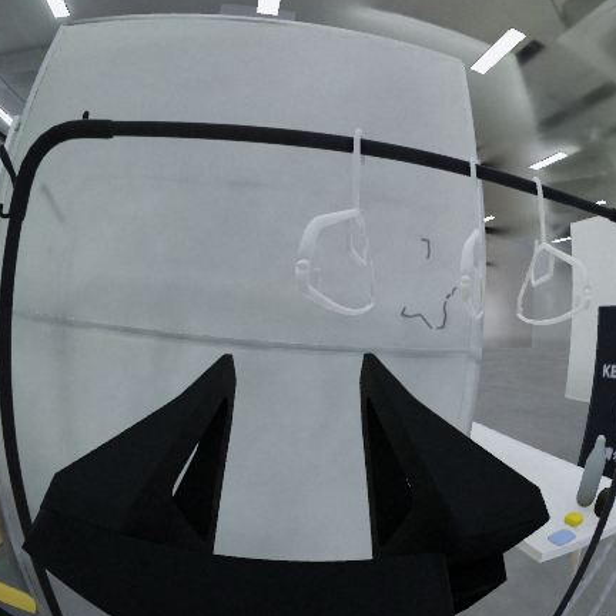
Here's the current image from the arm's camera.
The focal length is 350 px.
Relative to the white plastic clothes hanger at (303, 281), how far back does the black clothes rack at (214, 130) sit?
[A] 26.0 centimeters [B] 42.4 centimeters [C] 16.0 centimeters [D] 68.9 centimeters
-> [C] 16.0 centimeters
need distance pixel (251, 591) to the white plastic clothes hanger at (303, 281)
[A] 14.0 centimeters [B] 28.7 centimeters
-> [A] 14.0 centimeters
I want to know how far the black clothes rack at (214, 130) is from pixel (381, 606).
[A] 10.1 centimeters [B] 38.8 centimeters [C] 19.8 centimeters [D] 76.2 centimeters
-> [B] 38.8 centimeters
